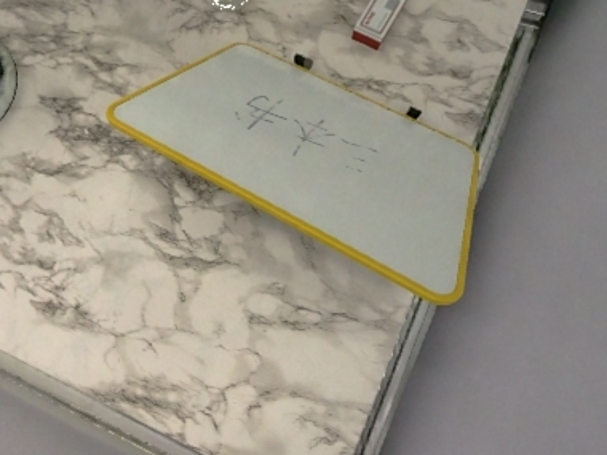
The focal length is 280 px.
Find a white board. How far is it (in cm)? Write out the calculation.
Position in the image: (355, 179)
Opposite edges: (174, 71), (469, 234)
Apparent size = sqrt((469 - 174)^2 + (234 - 71)^2) = 337 px
True size ≈ 29.8 cm
Depth = focal length * true size / apparent size = 280 * 29.8 / 337 = 24.8 cm
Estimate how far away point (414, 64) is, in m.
0.339
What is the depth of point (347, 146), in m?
0.257
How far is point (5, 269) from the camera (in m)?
0.373
